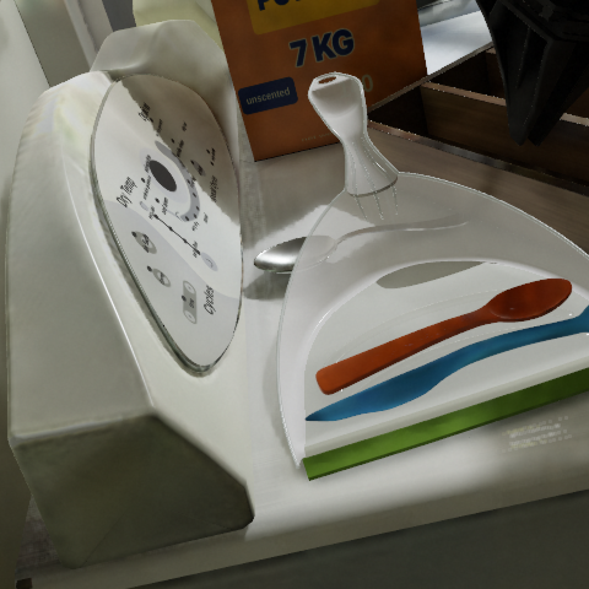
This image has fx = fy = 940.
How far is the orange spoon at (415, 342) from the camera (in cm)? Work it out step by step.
Actual size ≈ 15.9 cm
Edge pixels: (316, 380), (571, 285)
Size in pixels = √((571 − 316)² + (380 − 285)²) = 272 px
Depth = focal length × actual size / size in pixels = 940 × 15.9 / 272 = 54.9 cm
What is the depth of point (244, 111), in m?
0.803
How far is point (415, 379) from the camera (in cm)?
52.2
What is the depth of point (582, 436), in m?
0.461
